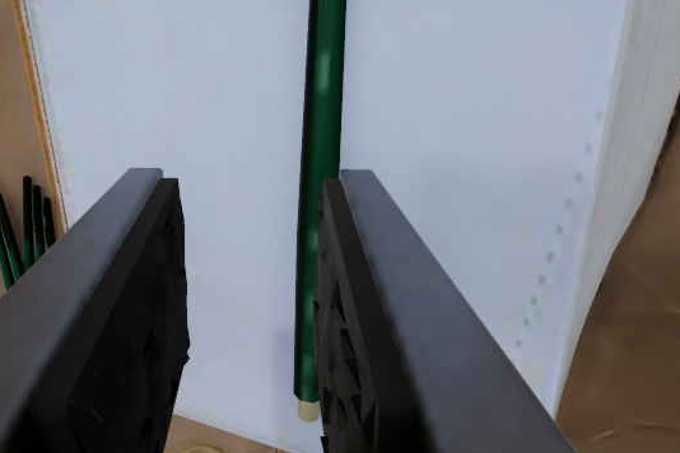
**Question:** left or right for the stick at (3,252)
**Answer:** left

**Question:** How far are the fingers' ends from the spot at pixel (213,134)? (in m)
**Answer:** about 0.045 meters

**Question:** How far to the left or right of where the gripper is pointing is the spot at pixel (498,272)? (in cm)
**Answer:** right 3.9 centimeters

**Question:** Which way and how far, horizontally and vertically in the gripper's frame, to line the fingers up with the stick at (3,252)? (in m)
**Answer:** left 0.122 meters; down 0.082 meters

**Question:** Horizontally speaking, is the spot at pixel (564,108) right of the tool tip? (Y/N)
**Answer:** Y

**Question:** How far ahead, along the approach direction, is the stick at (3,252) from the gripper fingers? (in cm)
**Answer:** about 19.1 centimeters

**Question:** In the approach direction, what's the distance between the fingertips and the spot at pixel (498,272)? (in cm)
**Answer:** about 2.0 centimeters

